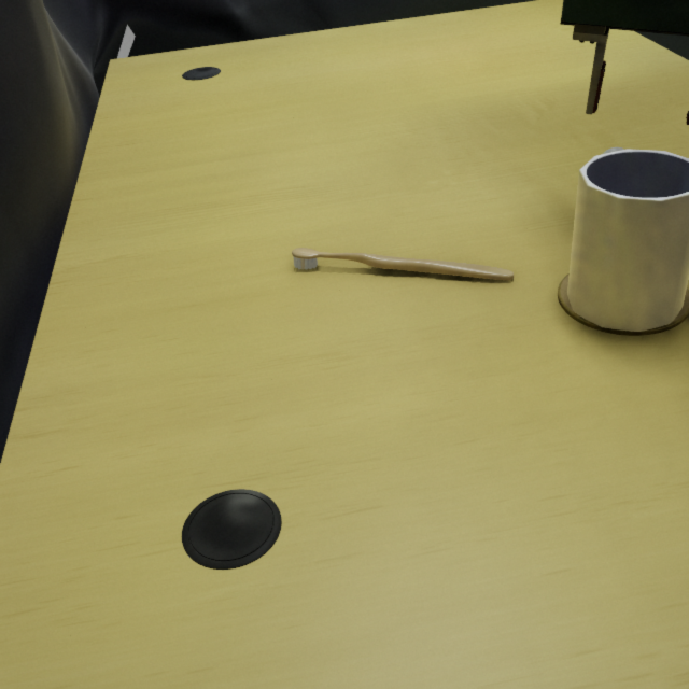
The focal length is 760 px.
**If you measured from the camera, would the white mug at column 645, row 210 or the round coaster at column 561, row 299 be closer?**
The white mug.

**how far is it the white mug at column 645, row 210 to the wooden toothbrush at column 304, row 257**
287 millimetres.

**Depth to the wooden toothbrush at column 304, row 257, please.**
668 millimetres.

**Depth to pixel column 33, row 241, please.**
741 millimetres.

